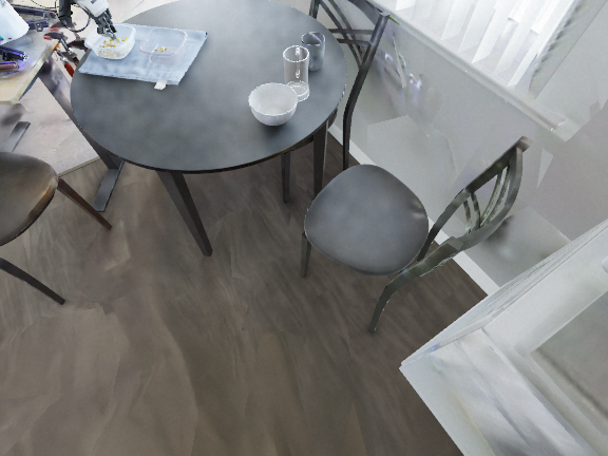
Q: Measure how far pixel (239, 170) and the clear plastic container at pixel (126, 33) are from each other. Give it in feet.
A: 2.8 ft
Q: How much more distant than the white bowl at pixel (277, 105) is pixel (52, 230), in feet?
A: 2.0 ft
Q: So which is further, the chair at pixel (365, 235) or pixel (68, 339)?
A: pixel (68, 339)
Q: Let me check the distance from the white bowl at pixel (277, 105) to the chair at pixel (365, 235). Give it in feet.
A: 1.9 ft
